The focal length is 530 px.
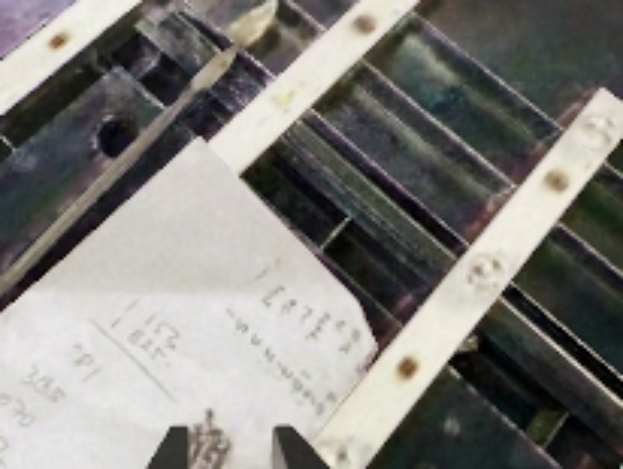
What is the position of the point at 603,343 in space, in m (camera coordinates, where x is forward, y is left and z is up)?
(0.221, -0.095, -0.038)

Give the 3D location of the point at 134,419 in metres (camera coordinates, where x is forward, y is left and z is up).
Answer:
(0.151, 0.055, -0.055)

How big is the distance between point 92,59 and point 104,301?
0.328ft

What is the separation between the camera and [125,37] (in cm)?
18.9

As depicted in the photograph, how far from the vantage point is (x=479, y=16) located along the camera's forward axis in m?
0.241

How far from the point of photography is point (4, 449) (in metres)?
0.138

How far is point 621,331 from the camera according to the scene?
0.225 meters

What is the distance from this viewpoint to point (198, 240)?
164mm

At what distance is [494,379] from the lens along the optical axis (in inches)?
8.30

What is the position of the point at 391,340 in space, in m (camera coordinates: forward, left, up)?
(0.189, -0.021, -0.034)

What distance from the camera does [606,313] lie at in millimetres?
225

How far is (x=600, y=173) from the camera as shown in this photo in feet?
0.765

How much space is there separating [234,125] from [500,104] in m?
0.111

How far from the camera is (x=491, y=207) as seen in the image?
22.4 centimetres
